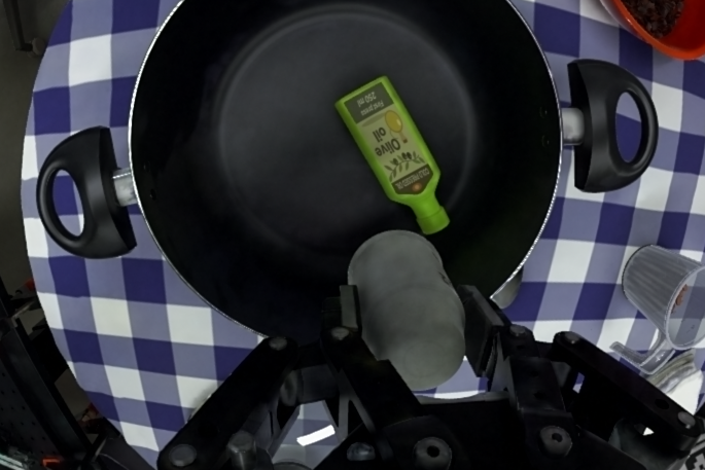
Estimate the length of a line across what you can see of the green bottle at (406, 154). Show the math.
Actual span ≈ 4.3 cm
Edge pixels: (374, 173), (426, 144)
Apparent span = √((426 − 374)² + (173 − 144)²) = 60 px
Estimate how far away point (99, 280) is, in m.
0.353
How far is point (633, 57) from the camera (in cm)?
26.1
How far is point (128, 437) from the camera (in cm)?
42.6
